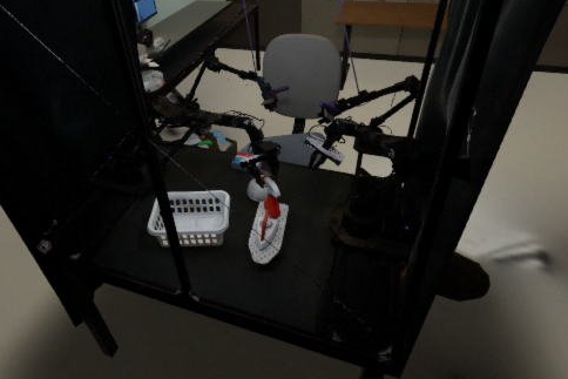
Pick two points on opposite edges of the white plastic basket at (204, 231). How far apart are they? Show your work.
Physical size ≈ 20.1 cm
Edges: (198, 191), (201, 246)
Apparent size = sqrt((201 - 198)^2 + (246 - 191)^2) = 55 px
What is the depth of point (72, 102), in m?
1.466
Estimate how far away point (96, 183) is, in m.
1.537
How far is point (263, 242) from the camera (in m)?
1.205
